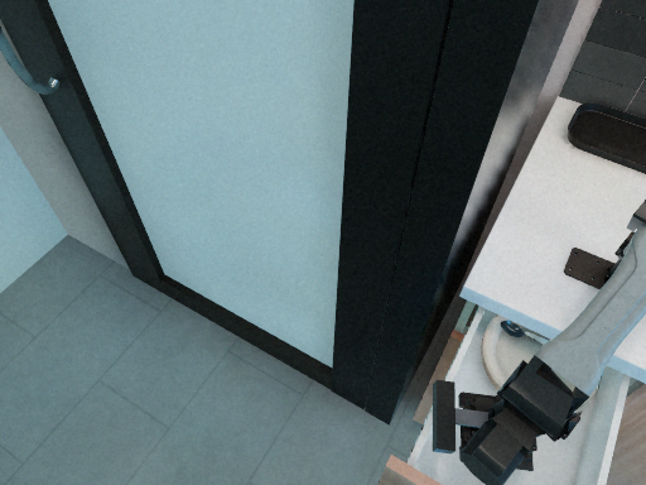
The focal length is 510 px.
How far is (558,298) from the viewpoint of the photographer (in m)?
0.891

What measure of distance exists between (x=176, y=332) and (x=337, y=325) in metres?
0.749

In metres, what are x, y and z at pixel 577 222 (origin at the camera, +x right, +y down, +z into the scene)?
(0.500, -0.038, 0.997)

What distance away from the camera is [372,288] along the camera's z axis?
108.9 cm

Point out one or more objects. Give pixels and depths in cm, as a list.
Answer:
- black tray (588, 130): 116.0 cm

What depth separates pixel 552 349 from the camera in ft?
1.806

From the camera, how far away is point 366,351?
132.2 centimetres

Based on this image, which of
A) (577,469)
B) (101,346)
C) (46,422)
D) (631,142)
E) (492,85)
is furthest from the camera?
(101,346)

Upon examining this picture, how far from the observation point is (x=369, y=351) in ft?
4.311

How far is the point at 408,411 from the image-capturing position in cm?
163.1

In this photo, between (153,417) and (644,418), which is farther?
(153,417)

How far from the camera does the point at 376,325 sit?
1193 mm

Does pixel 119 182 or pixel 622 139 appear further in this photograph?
pixel 119 182

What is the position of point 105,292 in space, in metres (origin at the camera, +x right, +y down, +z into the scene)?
(-0.812, 0.186, 1.891)

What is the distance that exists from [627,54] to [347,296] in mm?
806

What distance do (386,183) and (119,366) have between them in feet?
4.231

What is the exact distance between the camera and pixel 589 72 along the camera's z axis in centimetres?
116.5

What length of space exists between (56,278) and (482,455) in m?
1.807
